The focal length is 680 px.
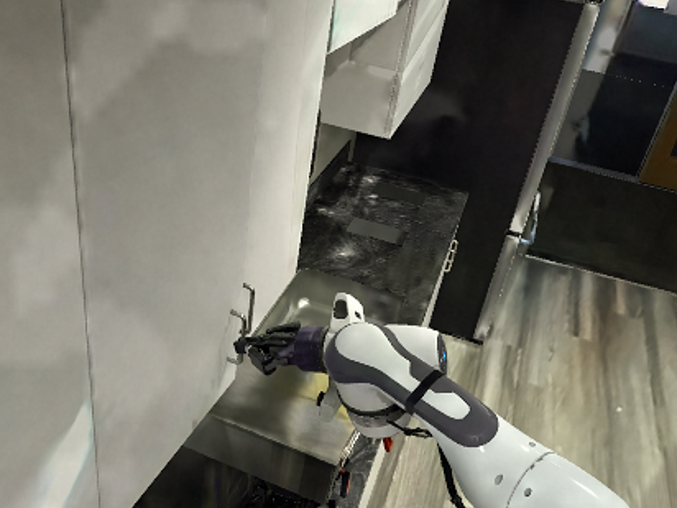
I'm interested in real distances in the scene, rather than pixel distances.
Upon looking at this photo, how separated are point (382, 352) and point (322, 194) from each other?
85.23 inches

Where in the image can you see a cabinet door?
[151,133]

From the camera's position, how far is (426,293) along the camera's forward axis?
8.008 feet

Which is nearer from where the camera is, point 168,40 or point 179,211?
point 168,40

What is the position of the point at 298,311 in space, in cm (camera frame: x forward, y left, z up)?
(247.7, 14.7, -21.1)

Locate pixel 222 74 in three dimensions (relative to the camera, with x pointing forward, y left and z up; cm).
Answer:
(84.5, 14.1, 21.6)

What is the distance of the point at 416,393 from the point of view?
0.812 meters

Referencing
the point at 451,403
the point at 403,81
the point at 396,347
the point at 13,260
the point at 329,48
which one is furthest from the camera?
the point at 403,81

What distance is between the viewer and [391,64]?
2.271m

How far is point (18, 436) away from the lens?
0.640 m

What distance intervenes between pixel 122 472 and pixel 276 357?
0.955ft

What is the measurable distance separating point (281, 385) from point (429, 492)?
1.687 metres

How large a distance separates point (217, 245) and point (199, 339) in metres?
0.150

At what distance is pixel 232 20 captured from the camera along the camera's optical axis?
2.722 feet

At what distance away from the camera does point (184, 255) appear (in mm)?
889

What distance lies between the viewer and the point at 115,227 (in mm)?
714

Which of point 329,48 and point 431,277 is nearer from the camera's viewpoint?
point 329,48

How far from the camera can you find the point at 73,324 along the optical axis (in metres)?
0.686
